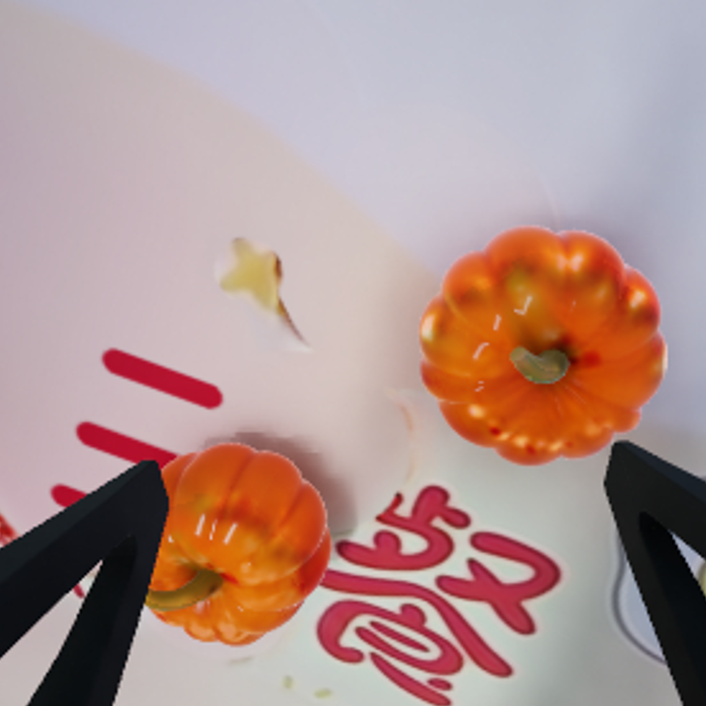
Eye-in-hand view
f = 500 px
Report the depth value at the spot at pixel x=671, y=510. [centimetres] 8.5 centimetres
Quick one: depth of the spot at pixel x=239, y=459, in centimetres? 22.2 centimetres
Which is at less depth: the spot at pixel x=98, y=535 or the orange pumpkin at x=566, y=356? The spot at pixel x=98, y=535
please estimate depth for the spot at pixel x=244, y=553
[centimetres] 20.5 centimetres
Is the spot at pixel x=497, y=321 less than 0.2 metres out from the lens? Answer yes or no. Yes
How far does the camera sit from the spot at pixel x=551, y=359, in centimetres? 14.4 centimetres
